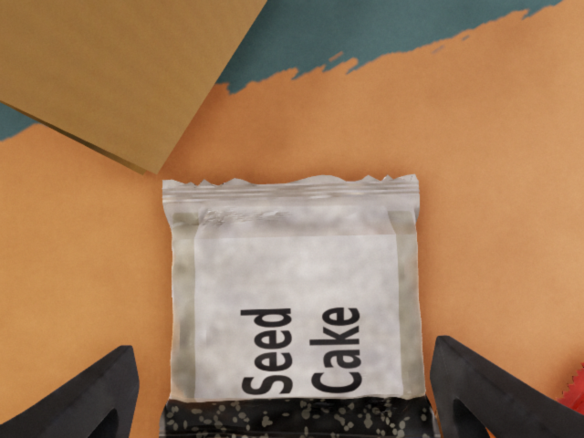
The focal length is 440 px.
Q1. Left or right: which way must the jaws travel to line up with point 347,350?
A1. right

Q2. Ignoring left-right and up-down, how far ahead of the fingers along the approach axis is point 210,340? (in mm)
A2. 6 millimetres

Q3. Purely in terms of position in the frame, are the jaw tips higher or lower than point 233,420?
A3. higher

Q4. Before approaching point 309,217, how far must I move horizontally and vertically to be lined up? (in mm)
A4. right 8 millimetres; up 26 millimetres

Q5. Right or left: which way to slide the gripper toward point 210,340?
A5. left

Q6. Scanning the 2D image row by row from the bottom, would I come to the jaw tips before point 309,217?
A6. yes

